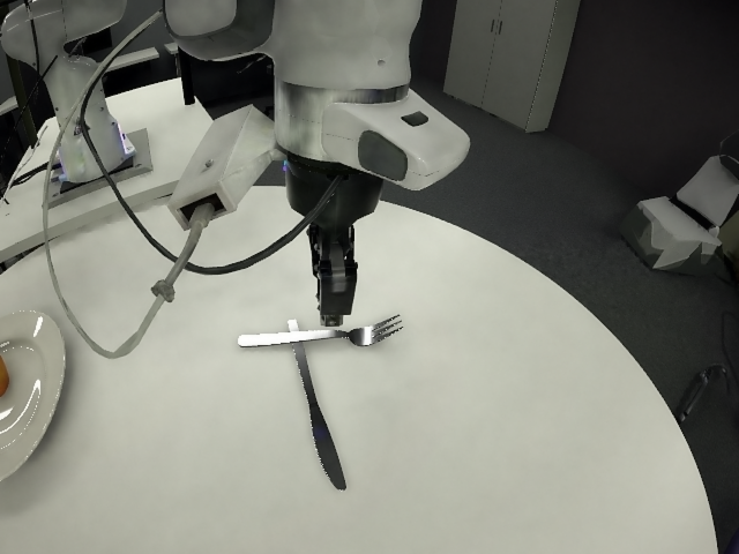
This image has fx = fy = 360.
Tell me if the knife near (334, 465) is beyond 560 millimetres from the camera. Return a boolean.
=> False
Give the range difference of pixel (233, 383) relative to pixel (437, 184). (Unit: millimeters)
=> Around -1825 millimetres
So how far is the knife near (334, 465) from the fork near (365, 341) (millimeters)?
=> Around 148 millimetres
